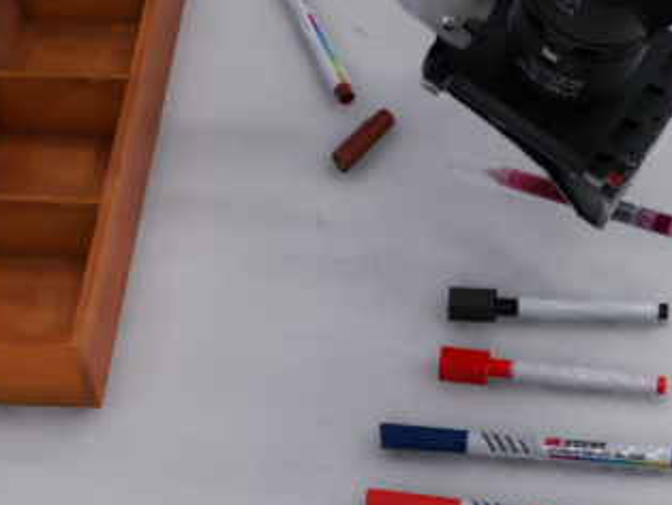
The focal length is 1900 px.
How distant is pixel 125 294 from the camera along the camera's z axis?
37.26 inches

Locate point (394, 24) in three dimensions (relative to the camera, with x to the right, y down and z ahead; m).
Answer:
(0.033, -0.125, 1.055)

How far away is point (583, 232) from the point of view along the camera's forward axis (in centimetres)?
94.9

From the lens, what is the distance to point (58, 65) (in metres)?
1.045

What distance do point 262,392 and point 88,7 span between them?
10.71 inches

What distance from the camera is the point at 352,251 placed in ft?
3.125

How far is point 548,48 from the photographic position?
0.749 meters

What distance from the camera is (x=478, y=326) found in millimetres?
916

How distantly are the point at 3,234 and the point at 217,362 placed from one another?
5.04 inches

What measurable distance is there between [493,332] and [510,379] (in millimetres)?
29

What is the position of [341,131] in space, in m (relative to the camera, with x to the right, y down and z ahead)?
(0.003, -0.063, 1.006)

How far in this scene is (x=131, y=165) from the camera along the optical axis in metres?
0.955

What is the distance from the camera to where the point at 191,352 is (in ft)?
3.017
